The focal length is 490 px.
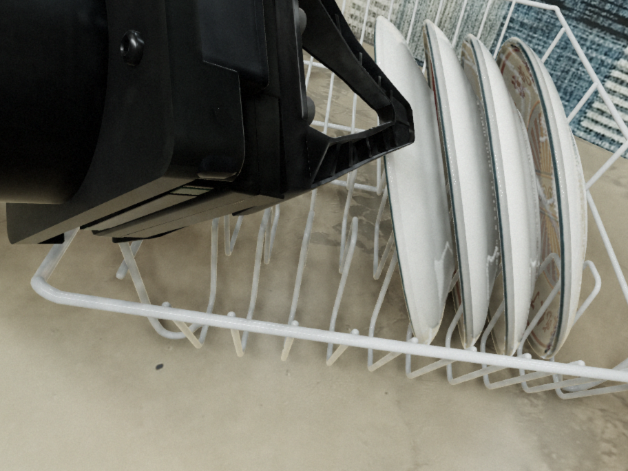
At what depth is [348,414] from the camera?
29.3cm

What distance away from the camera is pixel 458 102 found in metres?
0.216

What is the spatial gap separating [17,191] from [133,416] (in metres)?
0.211

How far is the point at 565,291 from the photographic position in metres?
0.220

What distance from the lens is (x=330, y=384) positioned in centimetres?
30.5

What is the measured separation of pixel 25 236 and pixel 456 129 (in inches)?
6.46

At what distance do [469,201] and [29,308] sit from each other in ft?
0.893

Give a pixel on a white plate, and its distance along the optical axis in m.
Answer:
(419, 230), 0.217 m

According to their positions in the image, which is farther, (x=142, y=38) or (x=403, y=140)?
(x=403, y=140)

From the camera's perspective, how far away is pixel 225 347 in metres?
0.315

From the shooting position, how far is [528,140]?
9.85 inches

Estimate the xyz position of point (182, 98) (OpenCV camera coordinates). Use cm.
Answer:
(-2.1, -2.2, 8.0)

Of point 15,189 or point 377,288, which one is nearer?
point 15,189

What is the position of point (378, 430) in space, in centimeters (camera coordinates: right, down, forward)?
(3.9, 11.8, 28.8)

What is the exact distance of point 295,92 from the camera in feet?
0.342

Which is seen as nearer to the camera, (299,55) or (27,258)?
(299,55)

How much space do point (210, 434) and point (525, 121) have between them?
0.290 metres

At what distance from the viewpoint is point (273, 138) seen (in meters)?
0.099
